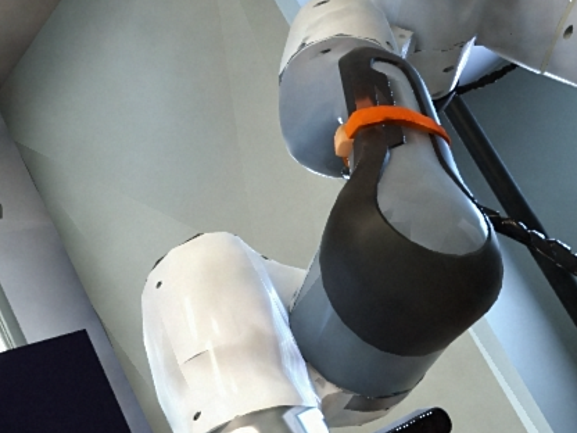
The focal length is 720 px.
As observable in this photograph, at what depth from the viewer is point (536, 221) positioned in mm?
1075

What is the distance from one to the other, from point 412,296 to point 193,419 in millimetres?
131

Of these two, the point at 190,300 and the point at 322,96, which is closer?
the point at 190,300

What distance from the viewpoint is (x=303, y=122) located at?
0.560 metres

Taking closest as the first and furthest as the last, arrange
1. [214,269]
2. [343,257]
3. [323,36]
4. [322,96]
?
[343,257] → [214,269] → [322,96] → [323,36]

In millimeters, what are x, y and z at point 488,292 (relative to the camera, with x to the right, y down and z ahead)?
(103, 39, 370)

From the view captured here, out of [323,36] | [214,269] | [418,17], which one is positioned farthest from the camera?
[418,17]

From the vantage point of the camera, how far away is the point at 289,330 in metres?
0.420

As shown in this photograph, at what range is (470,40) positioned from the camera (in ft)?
2.319

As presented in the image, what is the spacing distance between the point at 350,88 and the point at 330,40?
0.406 ft

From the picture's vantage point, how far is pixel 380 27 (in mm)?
626

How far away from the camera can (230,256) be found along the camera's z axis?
1.412ft

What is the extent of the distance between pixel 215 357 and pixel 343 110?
0.640ft

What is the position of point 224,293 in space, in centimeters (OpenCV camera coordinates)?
(-3.7, 4.4, 40.6)

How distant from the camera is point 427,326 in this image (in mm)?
357

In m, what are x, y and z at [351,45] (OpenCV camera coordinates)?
(0.050, -0.136, 0.588)

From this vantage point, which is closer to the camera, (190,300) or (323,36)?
(190,300)

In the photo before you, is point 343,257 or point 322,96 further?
point 322,96

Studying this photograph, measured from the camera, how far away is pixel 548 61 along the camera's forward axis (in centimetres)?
71.9

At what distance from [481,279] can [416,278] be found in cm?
3.7

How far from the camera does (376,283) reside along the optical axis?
355 mm

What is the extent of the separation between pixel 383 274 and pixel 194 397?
120 mm

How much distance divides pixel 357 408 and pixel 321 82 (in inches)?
9.49
